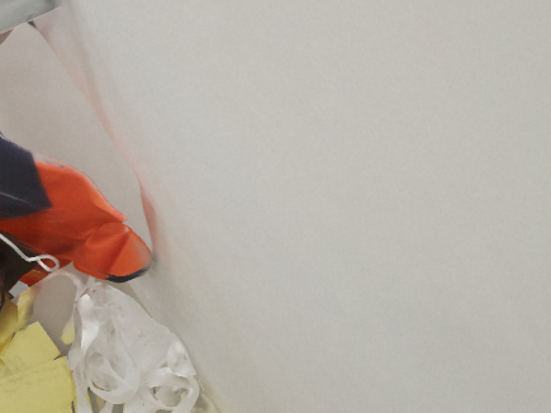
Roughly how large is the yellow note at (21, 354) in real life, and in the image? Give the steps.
Actual span ≈ 6.7 cm
Opposite edges: (6, 365), (48, 336)
Span in the image = sqrt((48 - 6)^2 + (365 - 336)^2) = 51 px
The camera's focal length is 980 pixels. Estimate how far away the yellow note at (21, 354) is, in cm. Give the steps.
Distance from the camera = focal length * actual span / span in the image = 980 * 6.7 / 51 = 128.7 cm
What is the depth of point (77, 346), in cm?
128.9
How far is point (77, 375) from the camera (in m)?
1.247
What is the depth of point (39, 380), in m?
1.284
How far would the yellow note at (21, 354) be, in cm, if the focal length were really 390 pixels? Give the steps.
Distance from the camera = focal length * actual span / span in the image = 390 * 6.7 / 51 = 51.2 cm
